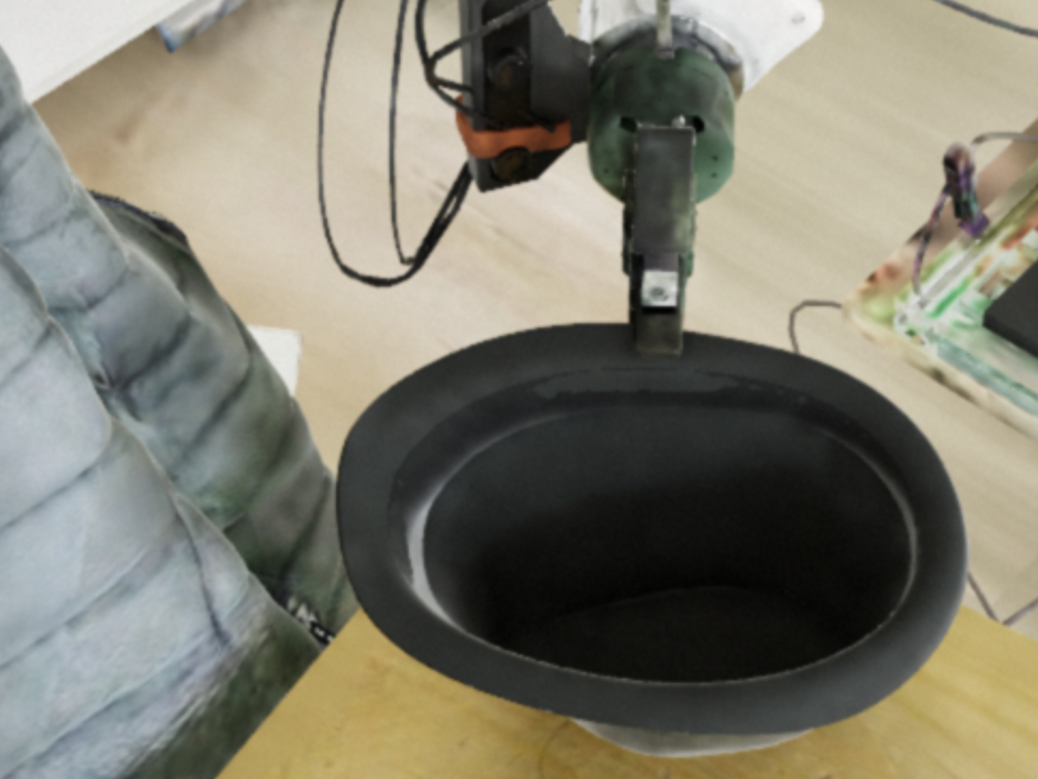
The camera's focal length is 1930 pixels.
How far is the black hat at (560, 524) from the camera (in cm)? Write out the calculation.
Physical size ≈ 27.9 cm
Edges: (336, 487), (965, 592)
Size in pixels = √((965 - 336)² + (592 - 487)²) = 638 px
Depth = focal length × physical size / size in pixels = 1930 × 27.9 / 638 = 84.4 cm
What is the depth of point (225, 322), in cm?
109.8
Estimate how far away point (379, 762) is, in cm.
94.5
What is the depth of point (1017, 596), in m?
2.06
